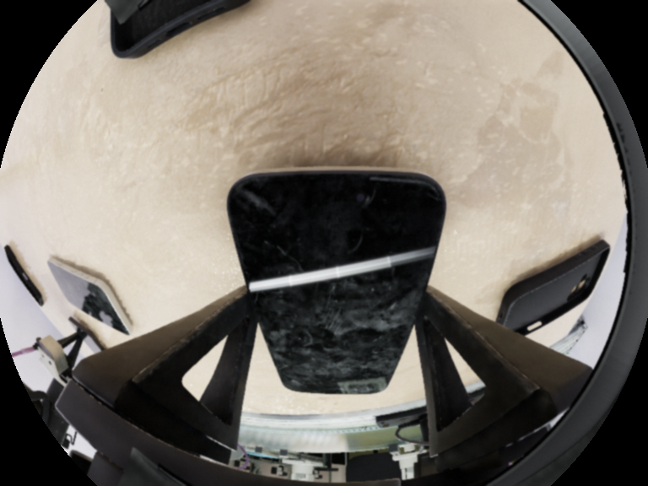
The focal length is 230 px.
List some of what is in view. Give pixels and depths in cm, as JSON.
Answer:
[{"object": "phone case", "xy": [553, 284], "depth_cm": 12.4}, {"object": "black phone", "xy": [348, 316], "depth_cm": 9.1}]

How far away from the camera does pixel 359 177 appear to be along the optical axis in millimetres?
62

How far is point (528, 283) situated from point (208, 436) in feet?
0.65

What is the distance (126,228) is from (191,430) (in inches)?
4.96

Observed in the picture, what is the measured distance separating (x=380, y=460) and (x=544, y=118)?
1978 mm

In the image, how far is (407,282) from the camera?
8.0 centimetres

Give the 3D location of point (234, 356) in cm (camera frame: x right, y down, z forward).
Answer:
(-3.6, 4.6, 8.0)

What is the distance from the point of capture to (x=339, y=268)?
7.8 centimetres

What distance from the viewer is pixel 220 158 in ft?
0.29

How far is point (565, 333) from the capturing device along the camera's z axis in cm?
18.9

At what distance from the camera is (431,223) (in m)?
0.07

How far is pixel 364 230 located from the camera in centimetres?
7.0

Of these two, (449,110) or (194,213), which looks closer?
(449,110)

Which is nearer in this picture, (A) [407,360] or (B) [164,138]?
(B) [164,138]

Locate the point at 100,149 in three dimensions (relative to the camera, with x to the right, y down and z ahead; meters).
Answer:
(-0.129, -0.054, 0.079)

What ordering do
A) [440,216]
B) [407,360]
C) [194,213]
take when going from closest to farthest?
[440,216], [194,213], [407,360]

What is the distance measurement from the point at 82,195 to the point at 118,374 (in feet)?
0.51

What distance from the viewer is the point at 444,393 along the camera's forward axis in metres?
0.07
